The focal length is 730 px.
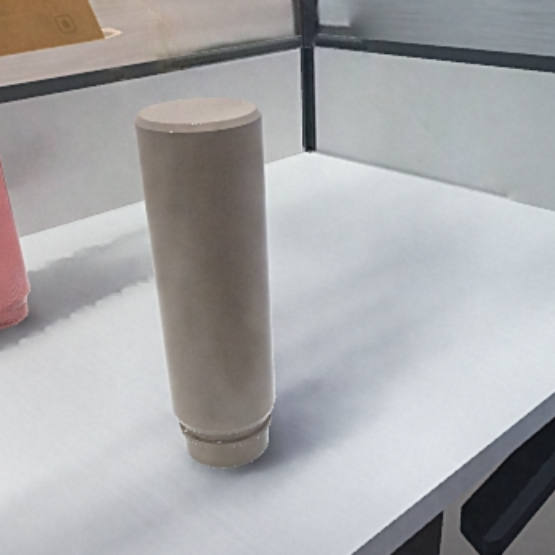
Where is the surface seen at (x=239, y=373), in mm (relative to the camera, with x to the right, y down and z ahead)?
(-19, 48, 359)

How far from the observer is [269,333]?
37.0cm

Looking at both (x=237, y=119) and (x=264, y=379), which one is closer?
(x=237, y=119)

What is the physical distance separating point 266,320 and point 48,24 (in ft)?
0.926

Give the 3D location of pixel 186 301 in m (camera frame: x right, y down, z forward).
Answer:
(-0.043, 0.012, 0.341)

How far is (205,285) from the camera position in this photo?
13.22 inches

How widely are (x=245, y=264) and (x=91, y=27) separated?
282 mm

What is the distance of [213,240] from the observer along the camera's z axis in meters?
0.327

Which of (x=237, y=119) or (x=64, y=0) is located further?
(x=64, y=0)

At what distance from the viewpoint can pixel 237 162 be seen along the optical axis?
318 mm

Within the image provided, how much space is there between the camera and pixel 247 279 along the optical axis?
1.122ft

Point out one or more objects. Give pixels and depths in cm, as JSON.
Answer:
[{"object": "beige bottle", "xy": [208, 288], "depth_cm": 33.6}]

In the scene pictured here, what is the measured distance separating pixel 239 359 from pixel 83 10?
311 millimetres

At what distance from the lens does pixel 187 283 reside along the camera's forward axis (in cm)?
33.7

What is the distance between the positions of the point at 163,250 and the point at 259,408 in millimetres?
100

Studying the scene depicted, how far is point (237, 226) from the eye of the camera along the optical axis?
329 mm

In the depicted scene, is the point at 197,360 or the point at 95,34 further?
the point at 95,34

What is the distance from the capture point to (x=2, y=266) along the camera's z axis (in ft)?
1.719
